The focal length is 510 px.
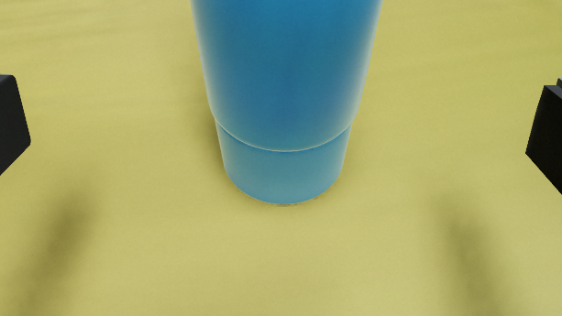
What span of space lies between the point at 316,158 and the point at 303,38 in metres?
0.035

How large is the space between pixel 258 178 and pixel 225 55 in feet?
0.112

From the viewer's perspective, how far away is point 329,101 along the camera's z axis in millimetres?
93

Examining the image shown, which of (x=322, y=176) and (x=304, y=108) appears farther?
(x=322, y=176)

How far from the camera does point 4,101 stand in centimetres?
7.6

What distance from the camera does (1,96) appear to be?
76 millimetres

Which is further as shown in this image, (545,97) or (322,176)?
(322,176)

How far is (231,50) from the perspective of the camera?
0.286ft

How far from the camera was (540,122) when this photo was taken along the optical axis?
0.261 ft

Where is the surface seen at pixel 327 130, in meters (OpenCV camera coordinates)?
(0.009, -0.006, 0.101)

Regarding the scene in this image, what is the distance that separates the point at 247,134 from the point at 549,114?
5.4 centimetres

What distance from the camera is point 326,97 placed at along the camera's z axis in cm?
9.2

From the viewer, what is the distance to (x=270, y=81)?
0.288 ft

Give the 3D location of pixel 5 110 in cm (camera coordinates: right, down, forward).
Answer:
(-4.2, -0.7, 7.7)

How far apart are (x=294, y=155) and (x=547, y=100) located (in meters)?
0.048

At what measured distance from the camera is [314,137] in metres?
0.101

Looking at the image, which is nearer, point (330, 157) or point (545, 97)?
point (545, 97)

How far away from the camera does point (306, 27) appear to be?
0.255ft

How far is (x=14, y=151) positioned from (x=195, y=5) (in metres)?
0.039

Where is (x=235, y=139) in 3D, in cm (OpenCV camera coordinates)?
(-1.0, -0.4, 10.7)
